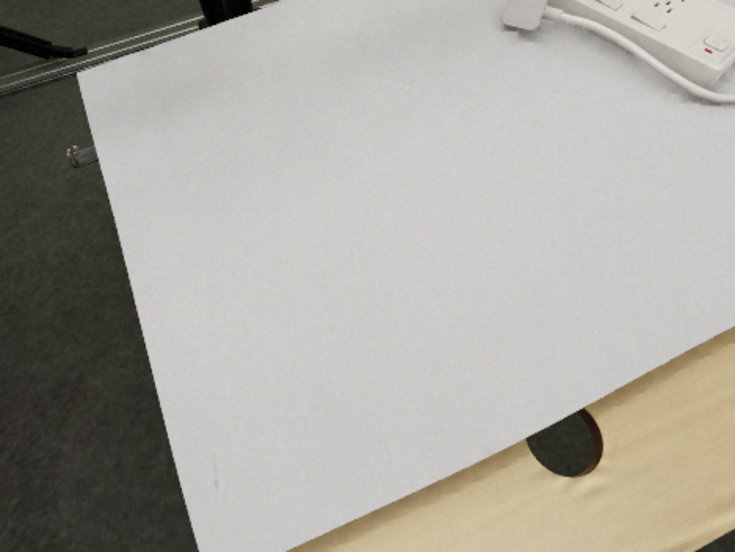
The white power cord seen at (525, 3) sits 18.4 in from the camera.
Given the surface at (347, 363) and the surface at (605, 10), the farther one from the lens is the surface at (605, 10).
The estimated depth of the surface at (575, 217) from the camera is 15.9 in.
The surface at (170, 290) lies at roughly 14.4 in from the camera.
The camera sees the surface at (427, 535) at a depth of 13.0 in.
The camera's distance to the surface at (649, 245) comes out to 15.6 in.
